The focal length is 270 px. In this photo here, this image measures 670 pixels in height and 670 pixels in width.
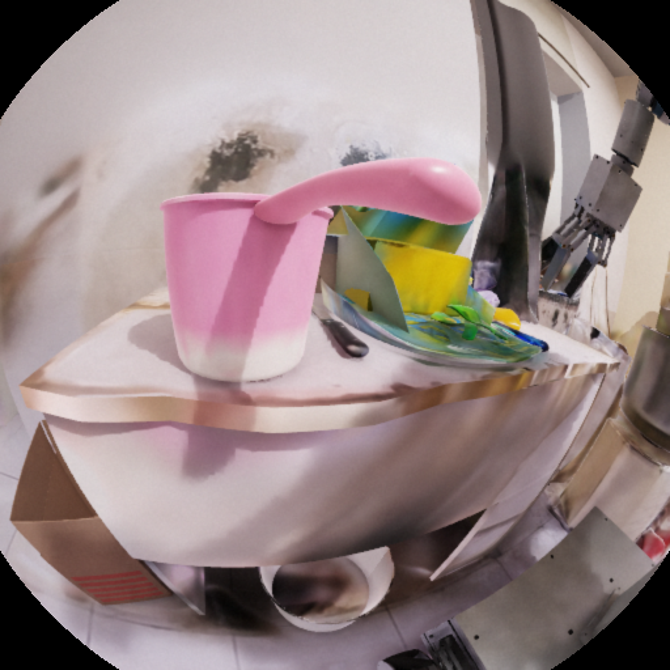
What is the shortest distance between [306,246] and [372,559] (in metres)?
0.74

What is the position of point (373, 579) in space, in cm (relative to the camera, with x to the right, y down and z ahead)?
(10.0, 63.1, 50.8)

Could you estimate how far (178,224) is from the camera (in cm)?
14.9

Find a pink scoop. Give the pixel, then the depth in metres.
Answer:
(259,309), 0.177 metres

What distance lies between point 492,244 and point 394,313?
1.614 ft

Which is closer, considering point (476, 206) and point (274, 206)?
point (476, 206)

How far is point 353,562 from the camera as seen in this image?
0.59 meters

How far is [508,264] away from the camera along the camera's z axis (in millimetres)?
643

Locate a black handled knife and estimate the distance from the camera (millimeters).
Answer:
[355, 351], 260 millimeters

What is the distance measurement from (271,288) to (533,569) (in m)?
0.68

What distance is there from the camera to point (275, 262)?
0.554ft

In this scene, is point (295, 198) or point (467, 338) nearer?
point (295, 198)

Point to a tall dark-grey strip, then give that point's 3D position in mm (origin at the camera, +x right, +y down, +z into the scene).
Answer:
(518, 97), at (574, -742, 485)

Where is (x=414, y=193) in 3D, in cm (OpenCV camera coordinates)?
(2.0, -3.6, 6.1)

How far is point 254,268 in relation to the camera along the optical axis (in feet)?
0.54

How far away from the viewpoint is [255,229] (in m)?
0.15

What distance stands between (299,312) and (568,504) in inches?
50.45

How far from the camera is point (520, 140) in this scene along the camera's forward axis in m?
0.54

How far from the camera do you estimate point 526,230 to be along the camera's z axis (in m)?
0.57

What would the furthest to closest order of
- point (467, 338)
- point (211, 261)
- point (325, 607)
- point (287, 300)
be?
point (325, 607) → point (467, 338) → point (287, 300) → point (211, 261)
